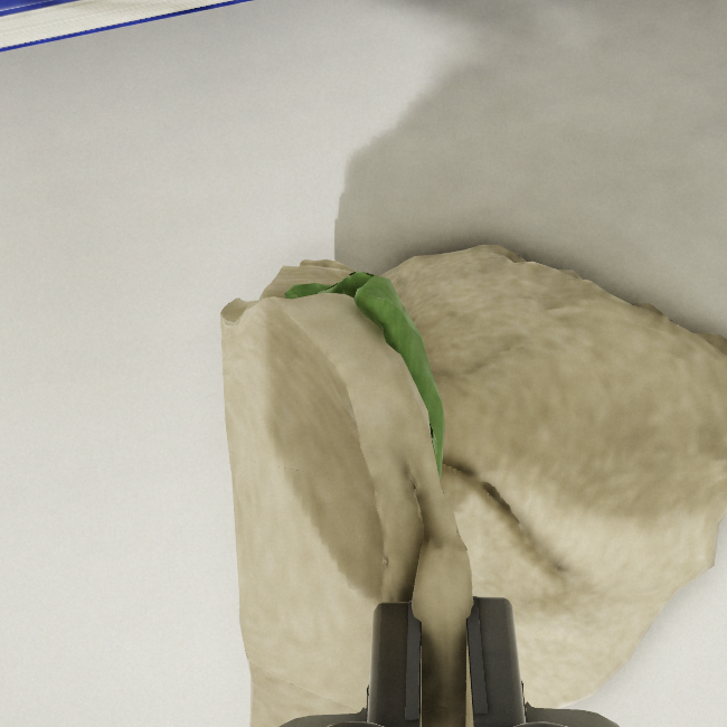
**Question:** how far is the point at (97, 528) from the point at (620, 642) in real life
[A] 5.2 inches [B] 9.0 inches
**Answer:** A

**Question:** Camera-to-point at (584, 60) range?
[A] 10.5 inches [B] 5.0 inches
**Answer:** A

**Question:** Please give distance of the point at (584, 60) from the point at (239, 423).
[A] 9.2 inches [B] 5.1 inches
**Answer:** B

**Question:** Given the point at (341, 625) and the point at (620, 642), return the one farther from the camera.
[A] the point at (341, 625) [B] the point at (620, 642)
**Answer:** B

**Question:** The point at (416, 649) is how far from the camera?
[A] 6.0 inches [B] 11.9 inches
**Answer:** A

